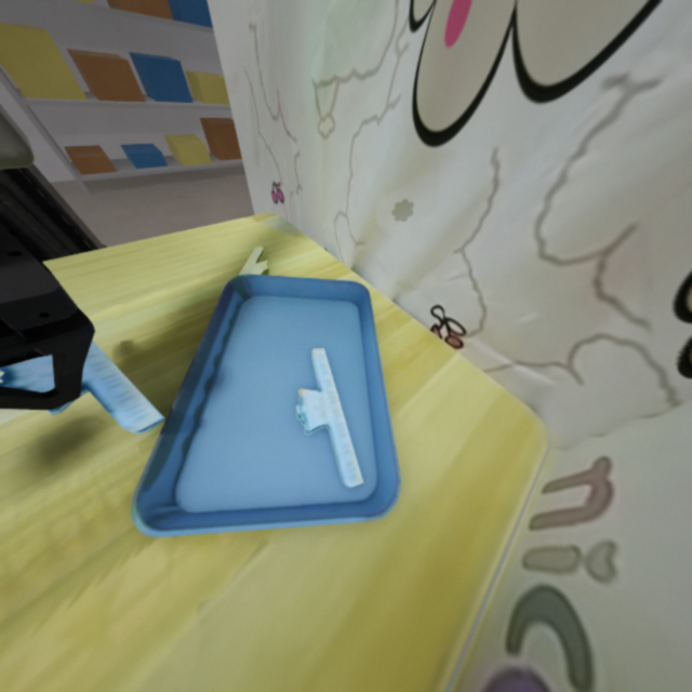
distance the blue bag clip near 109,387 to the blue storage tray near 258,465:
12.4 cm.
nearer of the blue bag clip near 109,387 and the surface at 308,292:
The blue bag clip near 109,387.
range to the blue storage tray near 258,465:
18.4 cm.
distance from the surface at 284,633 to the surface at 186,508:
10.6 cm.
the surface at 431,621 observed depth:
14.5 cm.
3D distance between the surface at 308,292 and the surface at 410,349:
16.5 cm.
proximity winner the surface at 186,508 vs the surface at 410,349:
The surface at 186,508.
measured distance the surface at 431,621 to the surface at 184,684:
15.5 cm.
